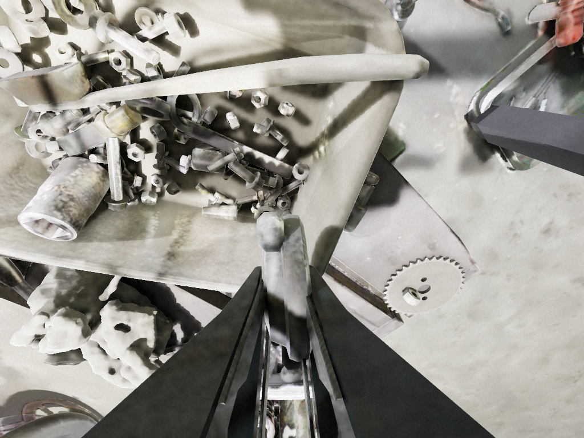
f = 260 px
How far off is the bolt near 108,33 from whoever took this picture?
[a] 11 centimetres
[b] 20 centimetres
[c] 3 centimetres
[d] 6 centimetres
[a]
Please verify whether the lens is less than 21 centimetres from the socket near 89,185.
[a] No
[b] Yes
[b]
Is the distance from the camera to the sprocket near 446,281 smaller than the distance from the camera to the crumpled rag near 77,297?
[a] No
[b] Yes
[a]
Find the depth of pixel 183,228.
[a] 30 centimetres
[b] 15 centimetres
[b]
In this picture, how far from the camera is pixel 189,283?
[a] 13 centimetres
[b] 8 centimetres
[a]
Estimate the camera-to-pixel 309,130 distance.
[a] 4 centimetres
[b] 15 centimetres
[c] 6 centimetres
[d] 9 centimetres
[b]
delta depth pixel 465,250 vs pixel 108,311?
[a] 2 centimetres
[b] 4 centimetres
[b]
